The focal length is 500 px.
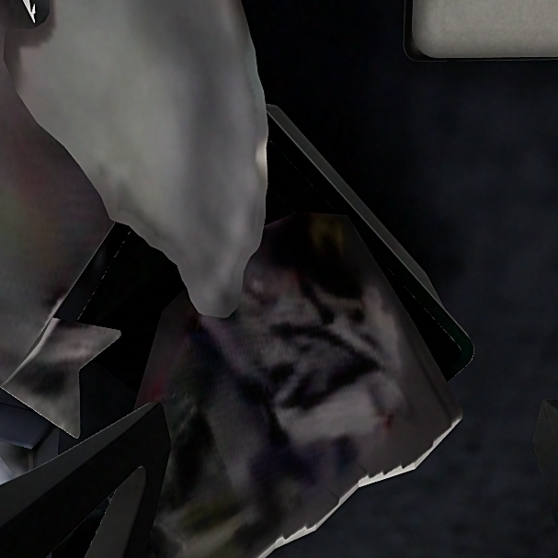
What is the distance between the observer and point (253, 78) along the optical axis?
265mm

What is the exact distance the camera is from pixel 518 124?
2.955ft

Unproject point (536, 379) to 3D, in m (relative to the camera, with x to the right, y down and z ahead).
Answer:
(0.630, 0.246, 1.127)

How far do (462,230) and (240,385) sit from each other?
25.50 inches

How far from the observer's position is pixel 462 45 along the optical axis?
2.301ft

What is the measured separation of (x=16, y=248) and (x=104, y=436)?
0.757 feet

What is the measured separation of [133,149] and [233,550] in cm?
66.5

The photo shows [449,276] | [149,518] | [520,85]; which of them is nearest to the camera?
[149,518]

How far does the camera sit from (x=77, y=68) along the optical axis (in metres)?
0.240

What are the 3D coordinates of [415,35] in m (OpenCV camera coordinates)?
(0.202, -0.356, 0.726)

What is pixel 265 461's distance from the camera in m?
0.642

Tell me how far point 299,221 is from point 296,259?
4.4 cm

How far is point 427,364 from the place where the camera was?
651 millimetres

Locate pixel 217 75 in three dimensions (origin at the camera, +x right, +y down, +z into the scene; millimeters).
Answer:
(-28, -99, 257)

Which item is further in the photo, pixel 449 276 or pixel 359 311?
pixel 449 276

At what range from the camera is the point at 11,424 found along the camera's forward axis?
42.3cm

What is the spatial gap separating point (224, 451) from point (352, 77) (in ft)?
2.247

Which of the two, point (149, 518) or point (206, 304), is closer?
point (149, 518)

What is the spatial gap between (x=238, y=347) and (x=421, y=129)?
618mm

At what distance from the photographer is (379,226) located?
94.1 cm

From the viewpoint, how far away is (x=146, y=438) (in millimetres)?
111

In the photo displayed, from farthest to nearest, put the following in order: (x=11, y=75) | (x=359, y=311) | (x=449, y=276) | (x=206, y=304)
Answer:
1. (x=449, y=276)
2. (x=359, y=311)
3. (x=206, y=304)
4. (x=11, y=75)
